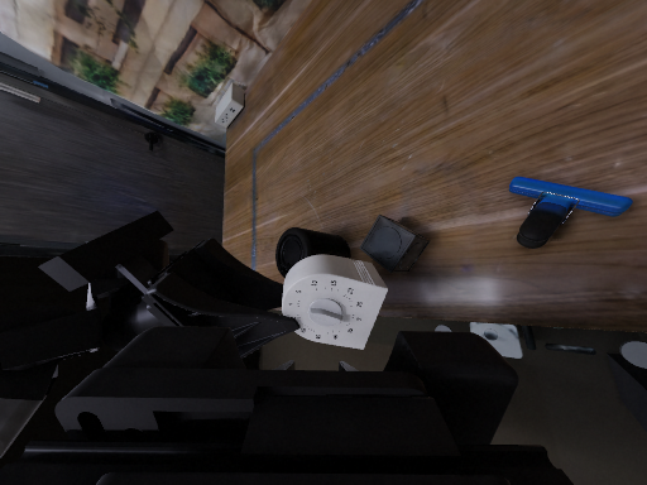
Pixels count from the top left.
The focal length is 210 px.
### Determine the axial distance between the fingertips and the dark grey block at 391,234. In centimetres, please.
13.7

### Determine the axial distance between the fingertips and the point at 94,292. In centimetres, please.
7.2

### Determine the axial distance between the fingertips and the white arched block at 339,283. In centimetres, please.
5.1

### Determine the axial distance between the fingertips and the point at 363,195. In centimetres, please.
25.3

### Determine the axial distance between the fingertips and the point at 586,119. In centimetres, please.
11.3

### Where do I need to move, side to side and up and down, to be pointing at the dark grey block at 391,234 (centimetres)? Positive means right and down.
[+8.8, -5.2]

